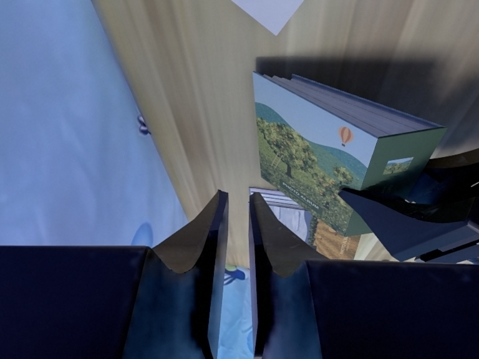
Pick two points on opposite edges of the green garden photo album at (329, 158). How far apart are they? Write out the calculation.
True size ≈ 16.5 cm
Opposite edges: (257, 134), (412, 187)
Apparent size = √((412 - 257)² + (187 - 134)²) = 164 px
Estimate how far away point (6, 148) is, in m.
0.218
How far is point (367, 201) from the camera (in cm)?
30.2
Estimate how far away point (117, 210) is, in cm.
39.0
